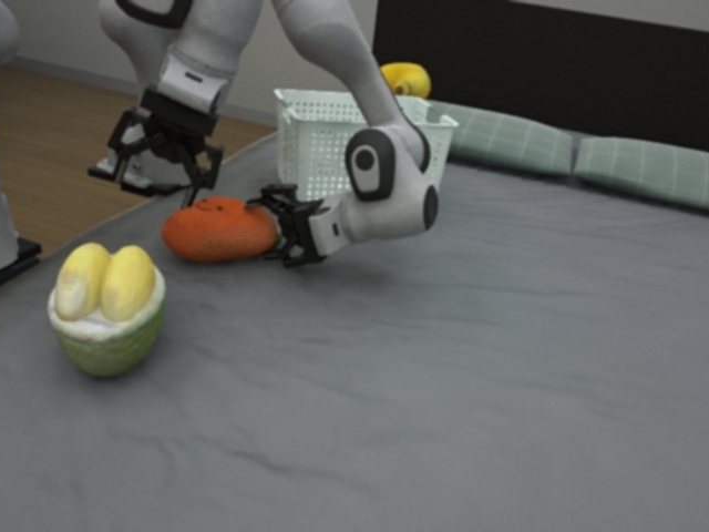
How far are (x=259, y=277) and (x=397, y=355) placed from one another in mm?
298

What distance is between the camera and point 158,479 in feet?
2.450

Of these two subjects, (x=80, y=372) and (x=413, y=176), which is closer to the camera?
(x=80, y=372)

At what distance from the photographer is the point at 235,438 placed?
0.808m

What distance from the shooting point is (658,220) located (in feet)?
5.358

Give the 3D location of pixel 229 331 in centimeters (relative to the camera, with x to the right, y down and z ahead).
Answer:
(-18.3, 9.7, 99.0)

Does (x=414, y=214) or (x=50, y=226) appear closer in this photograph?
(x=414, y=214)

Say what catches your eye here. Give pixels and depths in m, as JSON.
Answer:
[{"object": "green checked pillow", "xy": [521, 139], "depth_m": 1.851}]

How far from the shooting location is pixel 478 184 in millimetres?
1724

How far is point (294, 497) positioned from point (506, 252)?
772 mm

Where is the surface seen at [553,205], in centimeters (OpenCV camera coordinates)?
(49.4, -15.0, 164.1)

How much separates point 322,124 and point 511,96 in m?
1.387

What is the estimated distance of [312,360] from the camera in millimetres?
946

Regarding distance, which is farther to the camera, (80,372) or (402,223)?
(402,223)

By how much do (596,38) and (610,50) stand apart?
0.215 feet

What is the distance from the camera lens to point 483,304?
1.138m

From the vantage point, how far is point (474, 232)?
4.682 feet

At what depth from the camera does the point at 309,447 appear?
0.804 meters
